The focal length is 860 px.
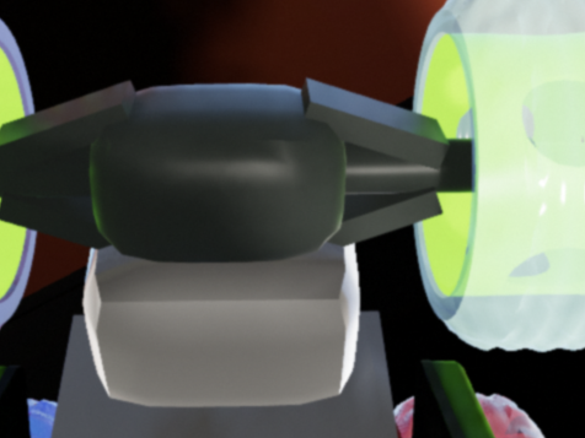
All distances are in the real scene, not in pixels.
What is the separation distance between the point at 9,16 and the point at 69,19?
7.6cm

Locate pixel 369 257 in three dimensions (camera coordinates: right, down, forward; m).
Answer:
(0.089, 0.044, 1.009)

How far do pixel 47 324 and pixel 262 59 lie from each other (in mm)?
492

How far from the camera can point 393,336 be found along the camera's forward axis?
901mm

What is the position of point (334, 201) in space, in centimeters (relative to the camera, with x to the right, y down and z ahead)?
(0.7, -0.3, 14.6)

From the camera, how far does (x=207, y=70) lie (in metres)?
1.168

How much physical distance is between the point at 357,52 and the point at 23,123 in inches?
41.91

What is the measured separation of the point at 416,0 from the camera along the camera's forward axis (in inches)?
45.38

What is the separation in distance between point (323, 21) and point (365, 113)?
1.035 meters

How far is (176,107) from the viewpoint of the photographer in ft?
0.475

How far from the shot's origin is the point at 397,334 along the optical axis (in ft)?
2.958

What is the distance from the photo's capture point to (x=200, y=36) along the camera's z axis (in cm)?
113.8

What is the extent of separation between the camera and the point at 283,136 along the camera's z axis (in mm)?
139

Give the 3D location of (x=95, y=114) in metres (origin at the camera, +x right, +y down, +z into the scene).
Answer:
(-0.033, -0.018, 0.142)

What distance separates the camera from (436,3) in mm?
1159

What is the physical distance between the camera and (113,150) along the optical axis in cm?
13.8
